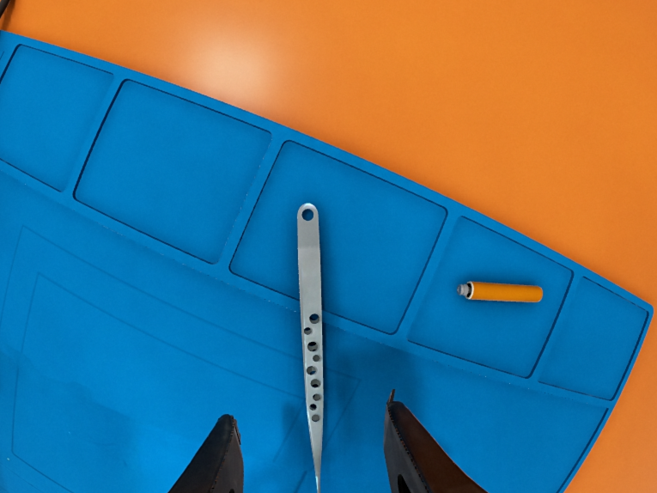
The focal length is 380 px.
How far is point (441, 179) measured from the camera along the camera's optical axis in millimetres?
166

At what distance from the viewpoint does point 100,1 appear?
0.471ft

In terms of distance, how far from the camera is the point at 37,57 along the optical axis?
0.459ft

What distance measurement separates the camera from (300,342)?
6.40 inches

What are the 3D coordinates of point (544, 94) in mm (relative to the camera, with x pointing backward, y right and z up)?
(-168, 117, 79)

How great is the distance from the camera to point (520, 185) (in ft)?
0.557

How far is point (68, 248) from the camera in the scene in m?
0.150

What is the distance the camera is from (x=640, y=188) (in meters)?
0.179

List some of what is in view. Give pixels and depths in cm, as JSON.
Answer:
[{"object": "silver perforated tweezers", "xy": [313, 257], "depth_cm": 15.4}, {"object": "orange cylinder", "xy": [528, 295], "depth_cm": 16.3}]

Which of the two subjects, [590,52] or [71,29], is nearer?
[71,29]

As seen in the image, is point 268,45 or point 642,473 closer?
point 268,45

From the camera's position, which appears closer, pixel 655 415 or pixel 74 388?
pixel 74 388

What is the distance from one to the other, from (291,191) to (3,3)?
0.213 metres

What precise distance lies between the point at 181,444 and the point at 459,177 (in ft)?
0.615

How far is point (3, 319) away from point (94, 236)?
8.2cm

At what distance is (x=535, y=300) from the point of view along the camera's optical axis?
16.4cm

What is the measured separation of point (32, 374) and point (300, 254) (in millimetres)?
163

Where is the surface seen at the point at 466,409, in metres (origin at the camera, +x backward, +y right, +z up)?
(-0.173, 0.071, -0.084)
